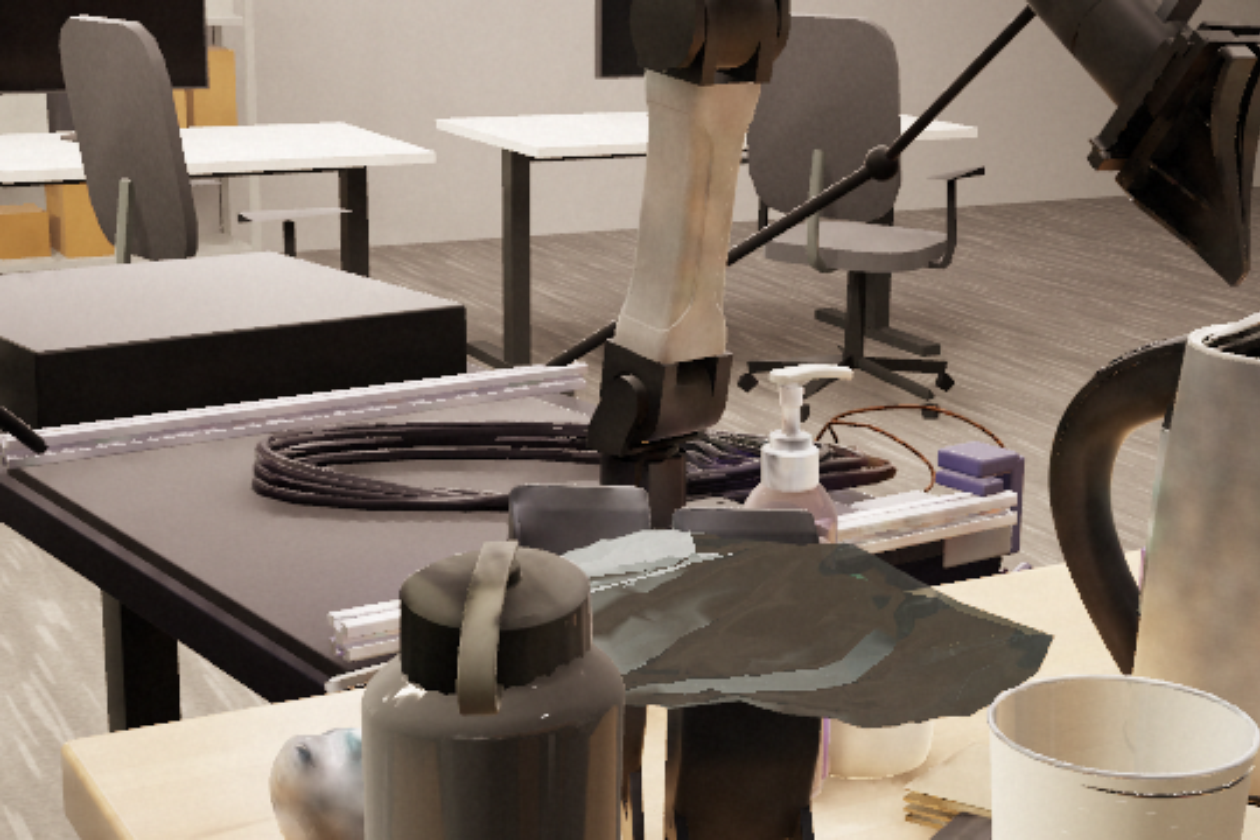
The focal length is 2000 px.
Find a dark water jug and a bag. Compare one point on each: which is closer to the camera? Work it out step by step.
Dark water jug: at (556, 768), depth ≈ 61.9 cm
Bag: at (843, 598), depth ≈ 68.4 cm
Compare the depths: 61.9 < 68.4
Closer to the camera: dark water jug
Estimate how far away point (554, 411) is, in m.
1.899
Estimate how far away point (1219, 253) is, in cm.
106.7
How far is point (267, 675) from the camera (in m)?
1.287
